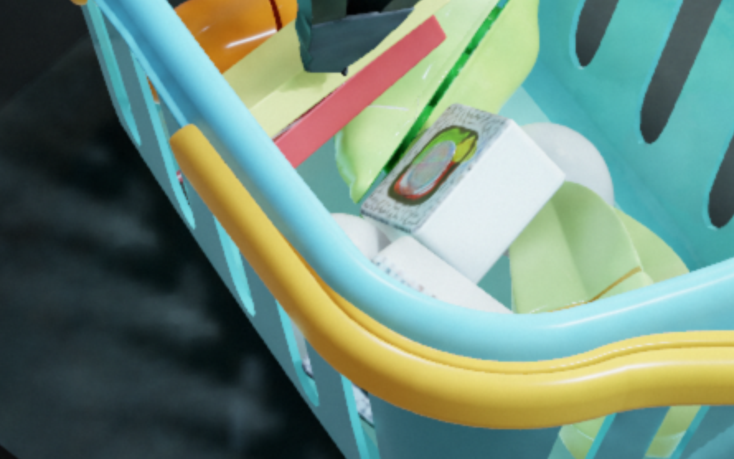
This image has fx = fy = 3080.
- Judge whether the white small block located at (465,179) lies more than 50 centimetres away from the camera. Reply YES or NO.
- YES
- Judge whether pixel (79,45) lies more than 40 centimetres away from the camera. Reply YES or NO.
- YES
- Judge whether pixel (429,349) lies more than 30 centimetres away from the camera. Reply YES or NO.
- YES
- Judge whether pixel (345,345) lies more than 40 centimetres away from the camera. Reply YES or NO.
- YES
- Judge whether pixel (289,200) lies more than 40 centimetres away from the camera. Reply YES or NO.
- YES
- Judge whether pixel (294,136) lies more than 40 centimetres away from the camera. Reply YES or NO.
- YES
- the depth at pixel (569,20)?
- ~82.1 centimetres
